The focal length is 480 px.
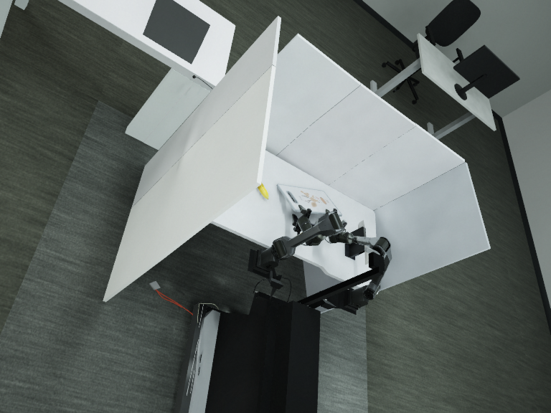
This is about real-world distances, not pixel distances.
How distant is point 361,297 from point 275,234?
0.562m

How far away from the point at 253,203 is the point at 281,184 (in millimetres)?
250

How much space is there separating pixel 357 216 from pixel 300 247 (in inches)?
23.19

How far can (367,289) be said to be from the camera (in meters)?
2.470

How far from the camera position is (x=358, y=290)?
255.0cm

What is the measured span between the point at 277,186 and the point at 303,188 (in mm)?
197

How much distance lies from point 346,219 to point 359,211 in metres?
0.156

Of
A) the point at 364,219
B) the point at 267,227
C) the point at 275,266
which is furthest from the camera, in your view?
the point at 364,219

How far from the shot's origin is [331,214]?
2110 mm

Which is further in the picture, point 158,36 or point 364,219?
point 364,219

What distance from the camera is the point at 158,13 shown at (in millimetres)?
2647

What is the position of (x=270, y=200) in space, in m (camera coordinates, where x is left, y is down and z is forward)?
(0.029, -0.033, 2.568)

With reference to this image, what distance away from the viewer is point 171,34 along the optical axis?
2645mm

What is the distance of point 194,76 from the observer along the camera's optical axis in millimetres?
2645

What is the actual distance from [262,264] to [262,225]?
26.3 cm

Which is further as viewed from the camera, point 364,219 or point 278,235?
point 364,219

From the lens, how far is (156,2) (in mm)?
2673

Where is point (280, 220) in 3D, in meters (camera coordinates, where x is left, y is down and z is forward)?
(-0.029, 0.075, 2.555)

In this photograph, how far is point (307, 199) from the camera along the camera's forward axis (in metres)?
2.670

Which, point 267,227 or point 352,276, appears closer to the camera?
point 267,227

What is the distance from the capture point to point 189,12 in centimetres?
281.8

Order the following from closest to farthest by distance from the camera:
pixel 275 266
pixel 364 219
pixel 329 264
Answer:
1. pixel 275 266
2. pixel 329 264
3. pixel 364 219

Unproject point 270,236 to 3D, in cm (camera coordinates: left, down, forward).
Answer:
(2.4, 15.6, 246.0)
